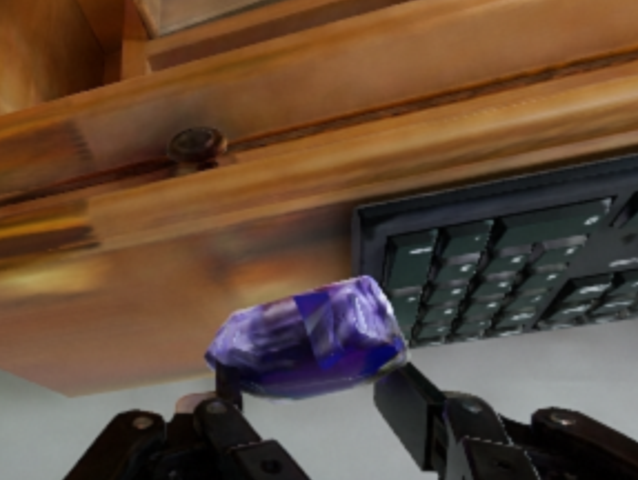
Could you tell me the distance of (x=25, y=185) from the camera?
19.3 centimetres

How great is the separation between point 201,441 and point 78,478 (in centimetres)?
3.2

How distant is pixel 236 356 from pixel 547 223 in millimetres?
122

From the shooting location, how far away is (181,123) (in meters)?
0.194

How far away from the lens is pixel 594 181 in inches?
7.20

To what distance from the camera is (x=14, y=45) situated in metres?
0.304

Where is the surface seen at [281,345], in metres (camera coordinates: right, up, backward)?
(-0.015, -0.032, -0.139)

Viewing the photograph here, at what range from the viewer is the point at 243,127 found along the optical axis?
0.201m

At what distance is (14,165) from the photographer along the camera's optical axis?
186mm

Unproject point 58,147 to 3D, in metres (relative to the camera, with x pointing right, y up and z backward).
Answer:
(-0.125, 0.044, -0.187)

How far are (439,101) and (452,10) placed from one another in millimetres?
35

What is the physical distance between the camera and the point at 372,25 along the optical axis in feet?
0.639

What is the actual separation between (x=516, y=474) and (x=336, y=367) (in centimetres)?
5.3

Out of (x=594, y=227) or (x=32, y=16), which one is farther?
(x=32, y=16)

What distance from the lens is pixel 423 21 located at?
19.4 centimetres

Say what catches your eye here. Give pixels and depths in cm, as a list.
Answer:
- wooden desk (294,87): 19.6 cm
